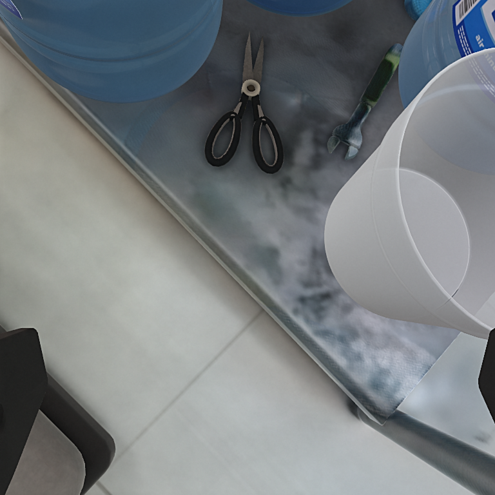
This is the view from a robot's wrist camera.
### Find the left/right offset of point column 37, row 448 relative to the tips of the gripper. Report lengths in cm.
20.2cm to the left, roughly.

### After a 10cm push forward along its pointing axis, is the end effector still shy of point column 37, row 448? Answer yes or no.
yes

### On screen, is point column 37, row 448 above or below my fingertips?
Point column 37, row 448 appears below the fingertips in the image.

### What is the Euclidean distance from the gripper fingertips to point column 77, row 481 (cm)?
41.6cm in a straight line.

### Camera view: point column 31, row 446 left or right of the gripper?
Point column 31, row 446? left.

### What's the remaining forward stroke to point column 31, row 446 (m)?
That'd be 0.223m.

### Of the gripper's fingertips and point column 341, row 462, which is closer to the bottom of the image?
Point column 341, row 462 is closer to the bottom edge than the gripper's fingertips.

